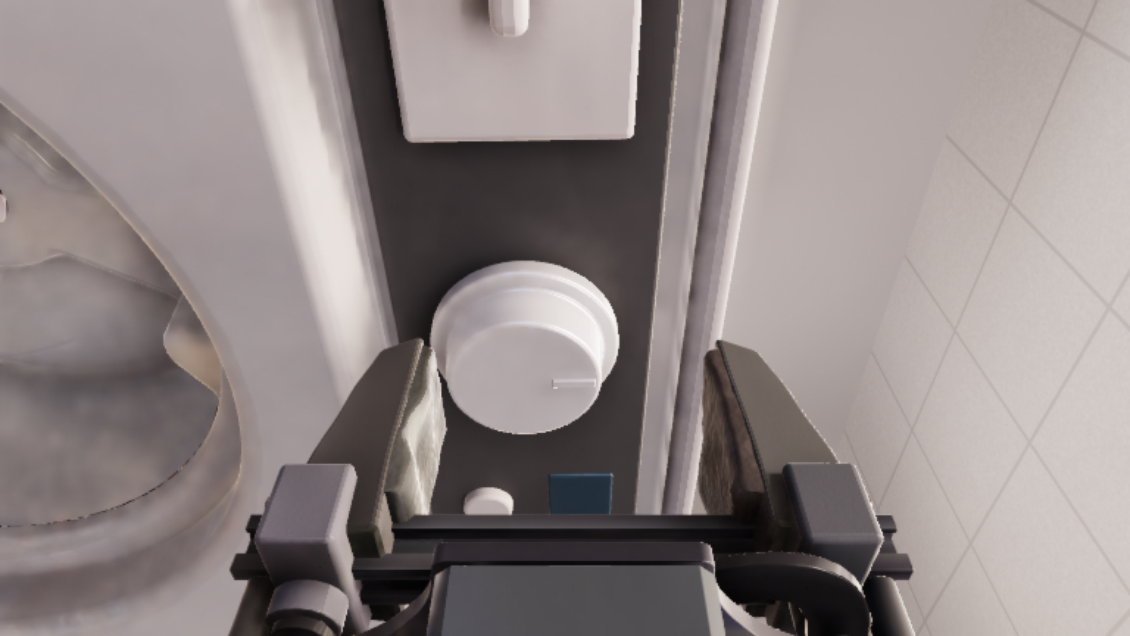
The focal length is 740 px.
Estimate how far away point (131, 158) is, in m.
0.15
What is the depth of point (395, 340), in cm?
20.7
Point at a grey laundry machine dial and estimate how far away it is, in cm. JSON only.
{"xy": [543, 324], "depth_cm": 17.6}
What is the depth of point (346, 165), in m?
0.17
